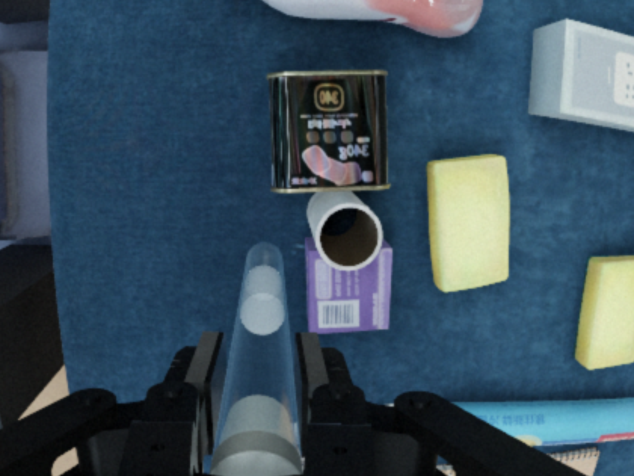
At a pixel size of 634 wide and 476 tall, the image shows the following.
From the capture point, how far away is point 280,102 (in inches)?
15.10

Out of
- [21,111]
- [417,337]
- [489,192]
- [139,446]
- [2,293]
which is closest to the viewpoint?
[139,446]

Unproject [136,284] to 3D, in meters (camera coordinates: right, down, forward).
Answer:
(-0.161, 0.044, 0.454)

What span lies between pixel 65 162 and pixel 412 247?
0.32 meters

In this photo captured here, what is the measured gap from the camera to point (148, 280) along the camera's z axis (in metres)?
0.45

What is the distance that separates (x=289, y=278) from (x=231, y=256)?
0.05 metres

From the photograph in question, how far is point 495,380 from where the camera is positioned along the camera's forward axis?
50.2 centimetres

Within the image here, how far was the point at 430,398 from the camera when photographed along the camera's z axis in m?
0.11

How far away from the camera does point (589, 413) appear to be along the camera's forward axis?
1.582ft

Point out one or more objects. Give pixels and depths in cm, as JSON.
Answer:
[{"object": "yellow sponge", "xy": [459, 227], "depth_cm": 42.7}, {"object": "black luncheon meat tin", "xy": [335, 127], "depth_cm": 38.9}, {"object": "clear tube", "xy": [263, 322], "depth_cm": 17.6}]

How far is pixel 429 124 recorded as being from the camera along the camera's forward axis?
44.2cm

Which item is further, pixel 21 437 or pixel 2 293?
pixel 2 293

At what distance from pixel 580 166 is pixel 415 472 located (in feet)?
1.42

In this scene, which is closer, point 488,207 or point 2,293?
point 488,207

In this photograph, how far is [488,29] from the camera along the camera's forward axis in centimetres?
42.7

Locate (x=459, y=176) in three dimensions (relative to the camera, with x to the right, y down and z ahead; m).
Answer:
(0.116, -0.049, 0.417)

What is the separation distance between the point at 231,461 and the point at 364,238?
30.8 centimetres

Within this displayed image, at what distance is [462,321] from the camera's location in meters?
0.48
